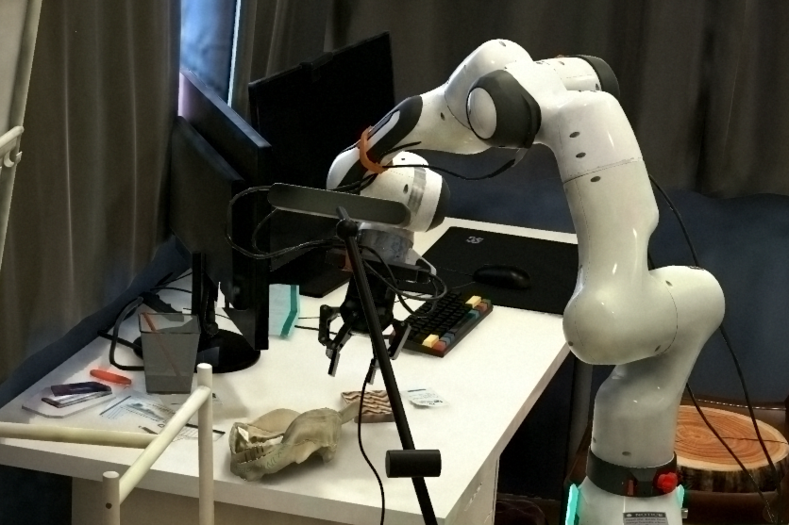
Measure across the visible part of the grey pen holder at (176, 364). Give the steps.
Real span ≈ 8.6 cm
Edges: (142, 352), (197, 352)
Span in pixels = 197 − 142 = 55 px
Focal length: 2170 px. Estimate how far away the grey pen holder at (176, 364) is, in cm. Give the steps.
Distance from the camera = focal length × real span ÷ span in pixels = 2170 × 8.6 ÷ 55 = 339.3 cm
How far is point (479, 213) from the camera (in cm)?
461.9
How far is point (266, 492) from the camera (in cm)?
314.8
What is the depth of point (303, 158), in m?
3.952
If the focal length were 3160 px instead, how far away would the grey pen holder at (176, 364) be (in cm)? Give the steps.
Distance from the camera = focal length × real span ÷ span in pixels = 3160 × 8.6 ÷ 55 = 494.1 cm
